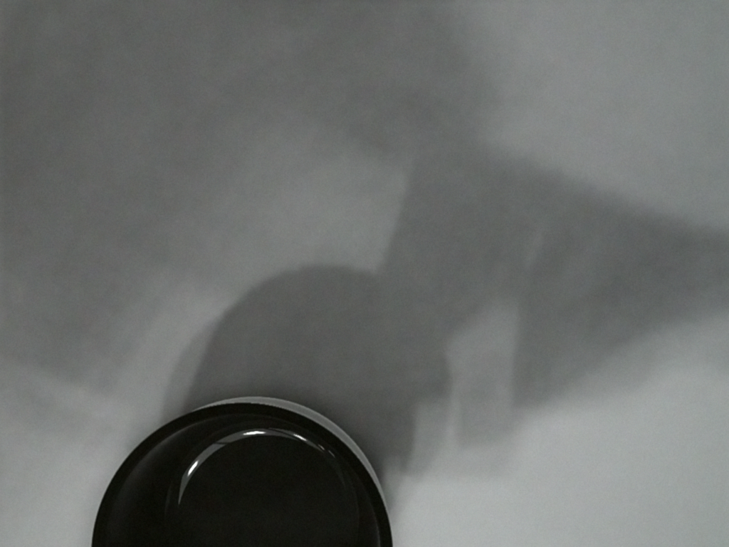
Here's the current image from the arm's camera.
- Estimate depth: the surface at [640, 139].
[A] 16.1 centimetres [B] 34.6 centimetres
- A
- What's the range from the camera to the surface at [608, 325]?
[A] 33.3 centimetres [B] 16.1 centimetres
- B
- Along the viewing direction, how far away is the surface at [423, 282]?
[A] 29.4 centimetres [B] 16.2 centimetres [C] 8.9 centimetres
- B
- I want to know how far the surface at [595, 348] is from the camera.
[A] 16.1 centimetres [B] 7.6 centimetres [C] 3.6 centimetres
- A
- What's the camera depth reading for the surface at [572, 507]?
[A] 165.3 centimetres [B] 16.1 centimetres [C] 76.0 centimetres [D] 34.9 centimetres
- B
